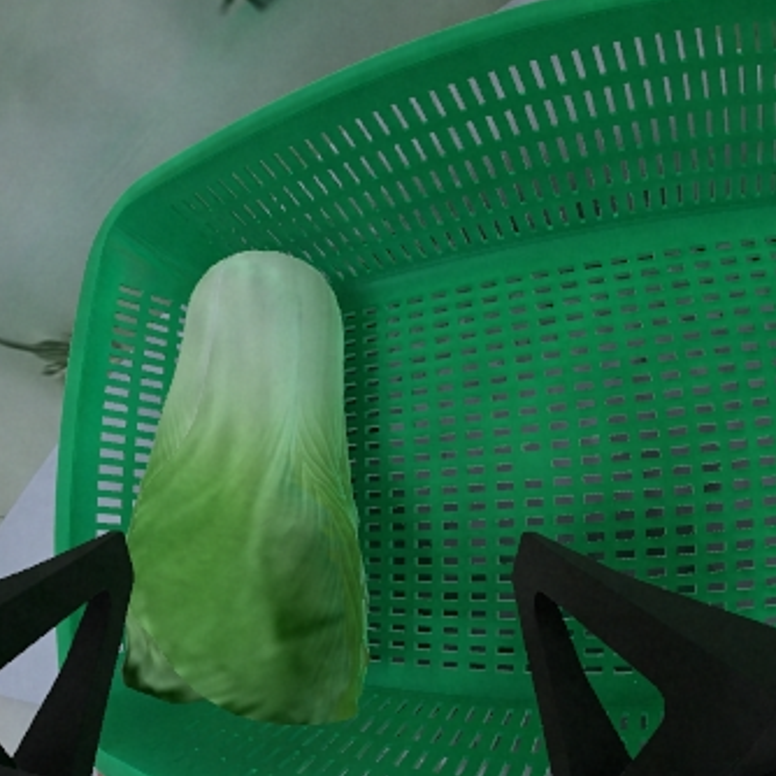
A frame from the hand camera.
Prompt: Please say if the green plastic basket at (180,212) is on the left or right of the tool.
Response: left

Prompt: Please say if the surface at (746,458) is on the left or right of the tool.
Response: right

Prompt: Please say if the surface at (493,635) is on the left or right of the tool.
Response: right

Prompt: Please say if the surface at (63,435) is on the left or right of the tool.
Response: left

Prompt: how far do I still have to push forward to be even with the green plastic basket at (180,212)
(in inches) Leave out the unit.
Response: 5.8

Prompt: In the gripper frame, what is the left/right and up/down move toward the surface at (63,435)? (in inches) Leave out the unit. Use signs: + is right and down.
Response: [-4.4, 0.5]

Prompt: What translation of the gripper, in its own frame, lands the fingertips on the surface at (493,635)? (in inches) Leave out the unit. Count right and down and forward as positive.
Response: [2.6, 3.0, 1.7]

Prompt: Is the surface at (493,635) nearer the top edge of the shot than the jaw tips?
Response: no

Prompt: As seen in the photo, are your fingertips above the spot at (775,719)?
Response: yes

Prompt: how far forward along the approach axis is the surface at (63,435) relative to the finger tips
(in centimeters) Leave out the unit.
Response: 9.1

